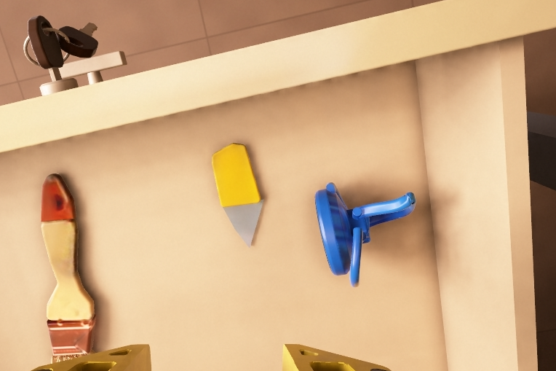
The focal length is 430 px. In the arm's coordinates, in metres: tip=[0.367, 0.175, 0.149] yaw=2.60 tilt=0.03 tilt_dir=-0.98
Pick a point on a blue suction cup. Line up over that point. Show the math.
Blue suction cup: at (342, 225)
Going straight down, the gripper lands at: (234, 206)
Offset right in the picture: about 0.067 m
Offset up in the picture: about 0.004 m
Picture right, in the arm's axes = (cos(yaw), sin(yaw)) = (cos(2.60), sin(2.60)) = (-0.857, 0.516)
Picture up, in the arm's axes = (-sin(yaw), cos(yaw)) = (-0.516, -0.857)
Move = offset right * picture right + offset up * picture up = 0.067 * (-0.857, 0.516) + 0.004 * (-0.516, -0.857) = (-0.059, 0.031) m
Goal = tip + move = (0.367, 0.175) + (-0.059, 0.031) = (0.308, 0.206) m
Distance to move = sqrt((-0.059)^2 + 0.031^2) = 0.067 m
Lined up before moving (within 0.02 m)? 0.067 >= 0.02, so no
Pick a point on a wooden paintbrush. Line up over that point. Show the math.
Wooden paintbrush: at (75, 324)
Going straight down, the gripper lands at: (234, 206)
Offset right in the picture: about -0.120 m
Offset up in the picture: about -0.092 m
Picture right, in the arm's axes = (cos(yaw), sin(yaw)) = (cos(2.60), sin(2.60)) = (-0.857, 0.516)
Picture up, in the arm's axes = (-sin(yaw), cos(yaw)) = (-0.516, -0.857)
Move = offset right * picture right + offset up * picture up = -0.120 * (-0.857, 0.516) + (-0.092) * (-0.516, -0.857) = (0.150, 0.017) m
Goal = tip + move = (0.367, 0.175) + (0.150, 0.017) = (0.517, 0.192) m
Distance to move = sqrt(0.150^2 + 0.017^2) = 0.151 m
Lined up before moving (within 0.02 m)? 0.151 >= 0.02, so no
